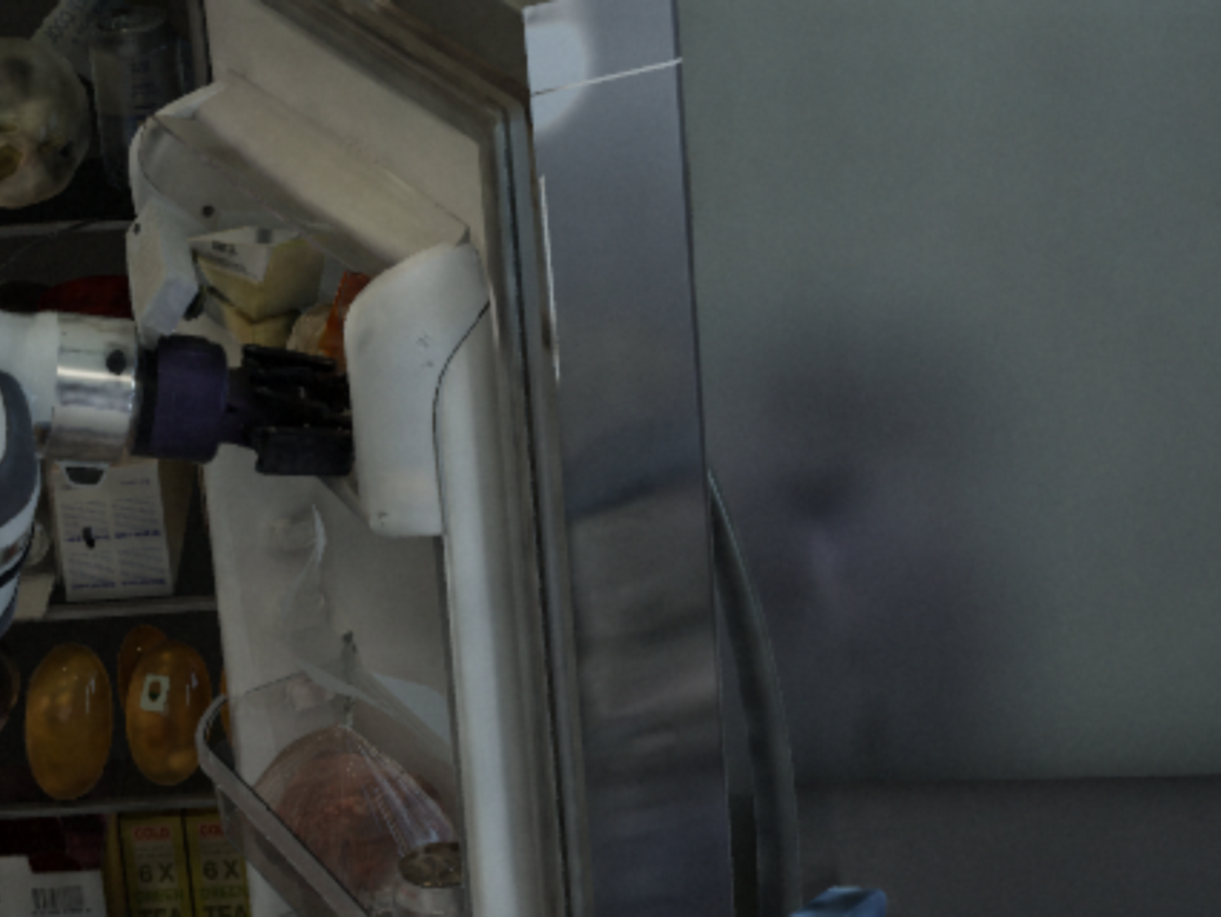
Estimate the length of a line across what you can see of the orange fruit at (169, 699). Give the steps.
True size ≈ 11.5 cm
Edges: (169, 639), (169, 784)
Size in pixels = 784 − 639 = 145 px
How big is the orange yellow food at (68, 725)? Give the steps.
True size ≈ 12.5 cm
Edges: (68, 641), (68, 799)
Size in pixels = 799 − 641 = 158 px
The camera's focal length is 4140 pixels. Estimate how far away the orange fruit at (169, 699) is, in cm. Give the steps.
Depth = focal length × true size ÷ size in pixels = 4140 × 11.5 ÷ 145 = 328.3 cm
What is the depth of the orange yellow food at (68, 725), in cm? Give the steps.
Depth = focal length × true size ÷ size in pixels = 4140 × 12.5 ÷ 158 = 327.5 cm
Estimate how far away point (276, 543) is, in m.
2.852
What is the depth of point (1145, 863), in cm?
357.2
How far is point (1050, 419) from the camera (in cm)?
355.9
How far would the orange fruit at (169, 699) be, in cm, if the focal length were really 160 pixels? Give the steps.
Depth = focal length × true size ÷ size in pixels = 160 × 11.5 ÷ 145 = 12.7 cm
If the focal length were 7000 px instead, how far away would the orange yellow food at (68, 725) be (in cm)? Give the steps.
Depth = focal length × true size ÷ size in pixels = 7000 × 12.5 ÷ 158 = 553.8 cm
